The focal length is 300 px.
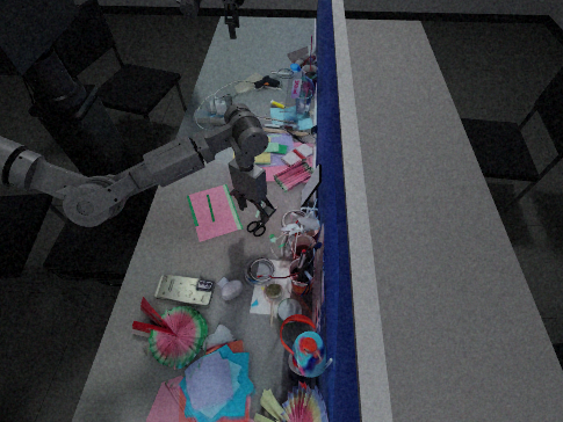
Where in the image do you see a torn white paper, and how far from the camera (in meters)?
[224, 333], 0.805 meters

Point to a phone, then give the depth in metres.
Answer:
(188, 295), 0.866 metres

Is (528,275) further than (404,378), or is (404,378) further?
(528,275)

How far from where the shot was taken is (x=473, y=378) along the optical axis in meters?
0.730

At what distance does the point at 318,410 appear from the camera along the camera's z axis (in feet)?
1.823

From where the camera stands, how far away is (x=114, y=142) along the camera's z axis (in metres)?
1.102

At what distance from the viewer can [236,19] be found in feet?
4.075

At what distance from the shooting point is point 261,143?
1.991 ft

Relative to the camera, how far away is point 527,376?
0.731 m

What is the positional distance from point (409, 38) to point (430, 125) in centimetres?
75.8

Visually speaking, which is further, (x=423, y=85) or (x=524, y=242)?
(x=524, y=242)

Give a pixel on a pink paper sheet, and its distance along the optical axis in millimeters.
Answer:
[224,204], 1074 millimeters

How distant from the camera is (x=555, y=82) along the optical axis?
5.036ft

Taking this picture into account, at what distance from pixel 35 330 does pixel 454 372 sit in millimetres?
1898

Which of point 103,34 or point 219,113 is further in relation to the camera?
point 103,34

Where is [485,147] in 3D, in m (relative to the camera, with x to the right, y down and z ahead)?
(1.100, -0.334, 1.649)

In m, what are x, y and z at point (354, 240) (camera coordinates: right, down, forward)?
(0.105, 0.044, 0.433)

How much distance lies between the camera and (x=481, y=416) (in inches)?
26.76

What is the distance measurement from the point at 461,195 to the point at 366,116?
0.528 metres

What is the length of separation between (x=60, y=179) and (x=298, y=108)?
3.342ft
